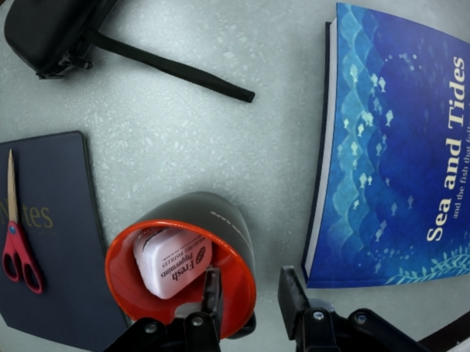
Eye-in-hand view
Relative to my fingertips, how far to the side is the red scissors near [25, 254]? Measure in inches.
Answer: Approximately 9.5 in left.
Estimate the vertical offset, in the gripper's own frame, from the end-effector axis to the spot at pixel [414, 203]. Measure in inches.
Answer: Go 1.4 in up.
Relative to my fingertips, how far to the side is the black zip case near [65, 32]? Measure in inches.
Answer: Approximately 5.3 in left.
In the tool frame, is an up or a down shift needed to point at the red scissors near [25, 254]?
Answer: You'd move down.
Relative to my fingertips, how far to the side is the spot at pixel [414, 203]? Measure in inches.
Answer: Approximately 5.0 in right.
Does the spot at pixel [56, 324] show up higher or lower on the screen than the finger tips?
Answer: In the 2D image, the spot at pixel [56, 324] appears lower than the finger tips.
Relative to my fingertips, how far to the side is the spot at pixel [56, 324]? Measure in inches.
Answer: Approximately 9.6 in left.
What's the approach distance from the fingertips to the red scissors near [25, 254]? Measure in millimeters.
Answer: It's 71 mm.
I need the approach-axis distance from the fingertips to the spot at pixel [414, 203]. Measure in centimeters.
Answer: Looks like 2.3 cm.
